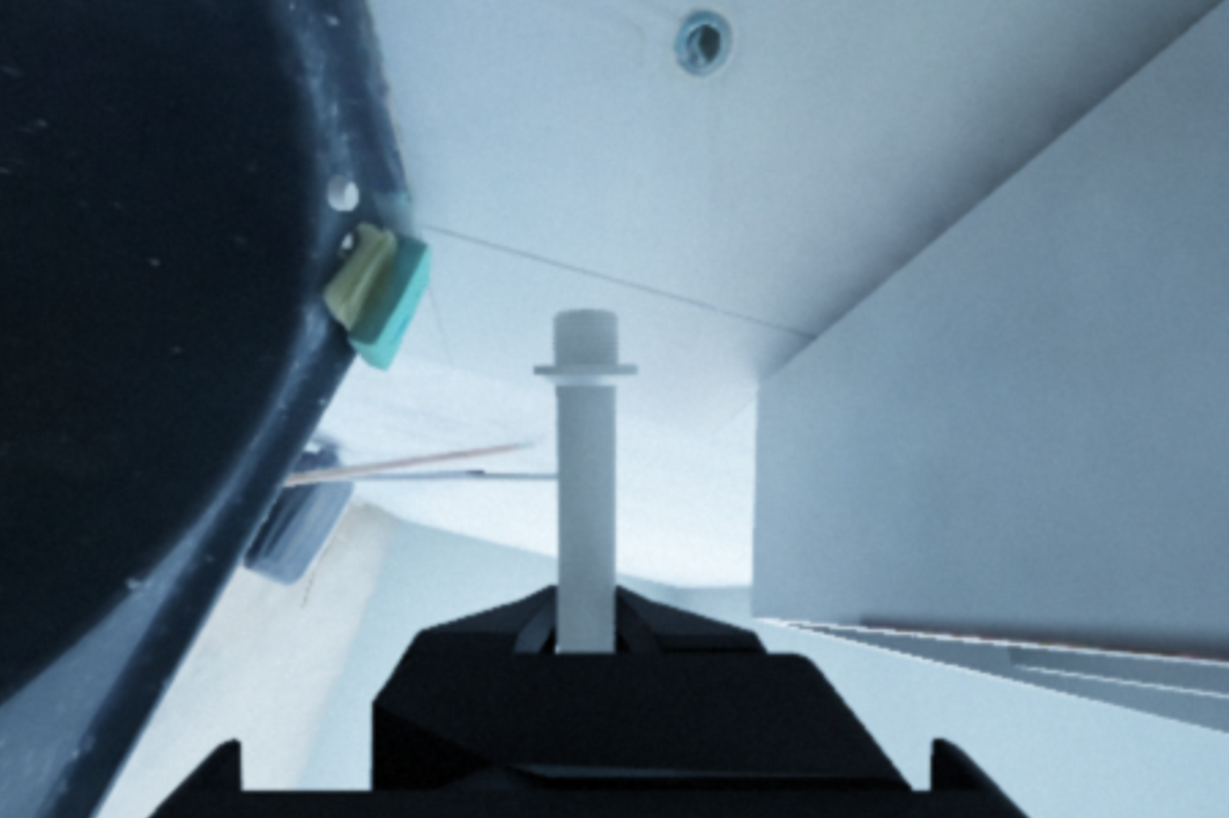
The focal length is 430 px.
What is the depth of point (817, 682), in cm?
6.4
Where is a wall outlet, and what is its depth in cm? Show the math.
Pixel: (715, 47)
Endpoints: (670, 43), (735, 43)
Apparent span = 735 - 670 = 65 px
Actual span ≈ 3.9 cm
Depth = focal length * actual span / apparent span = 430 * 3.9 / 65 = 25.8 cm
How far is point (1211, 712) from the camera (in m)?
0.475
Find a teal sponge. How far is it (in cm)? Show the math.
Pixel: (384, 324)
Endpoints: (364, 360), (421, 241)
Apparent span = sqrt((421 - 364)^2 + (360 - 241)^2) = 132 px
Actual span ≈ 12.1 cm
Depth = focal length * actual span / apparent span = 430 * 12.1 / 132 = 39.4 cm
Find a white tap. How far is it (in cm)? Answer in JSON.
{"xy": [581, 392], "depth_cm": 12.4}
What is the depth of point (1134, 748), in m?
0.962
